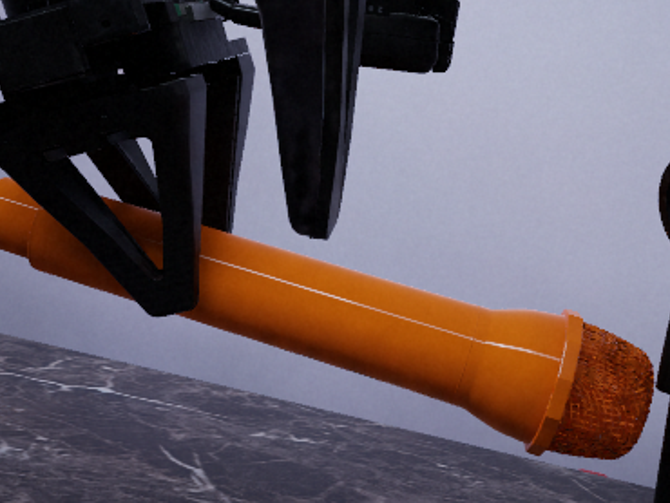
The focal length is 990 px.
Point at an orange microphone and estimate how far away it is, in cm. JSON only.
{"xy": [600, 380], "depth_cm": 32.2}
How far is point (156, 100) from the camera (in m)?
0.291
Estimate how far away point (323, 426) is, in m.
0.713
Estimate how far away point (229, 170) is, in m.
0.351
